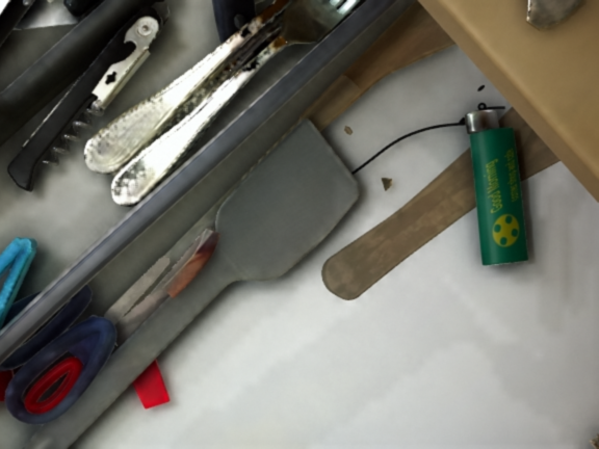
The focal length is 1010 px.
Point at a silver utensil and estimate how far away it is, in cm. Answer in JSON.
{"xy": [165, 157], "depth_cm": 57.8}
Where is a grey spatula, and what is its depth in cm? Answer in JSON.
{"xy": [311, 191], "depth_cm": 56.8}
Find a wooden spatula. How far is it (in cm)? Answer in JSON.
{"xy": [359, 263], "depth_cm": 57.2}
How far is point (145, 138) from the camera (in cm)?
58.2
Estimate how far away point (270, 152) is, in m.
0.57
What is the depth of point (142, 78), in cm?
59.4
